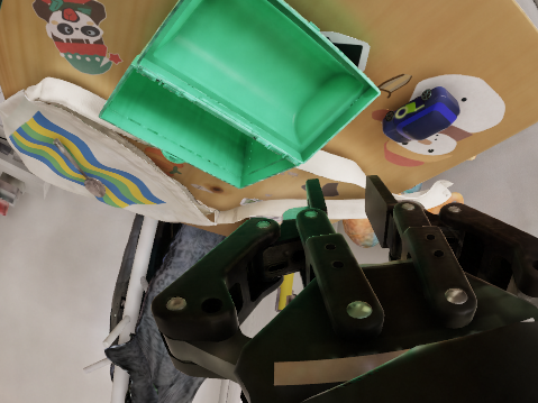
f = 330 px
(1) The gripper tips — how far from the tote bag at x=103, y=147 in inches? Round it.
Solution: 13 inches
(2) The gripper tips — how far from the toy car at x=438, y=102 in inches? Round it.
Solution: 5 inches
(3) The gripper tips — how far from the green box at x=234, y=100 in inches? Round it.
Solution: 4 inches
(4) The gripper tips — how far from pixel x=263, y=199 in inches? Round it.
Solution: 11 inches
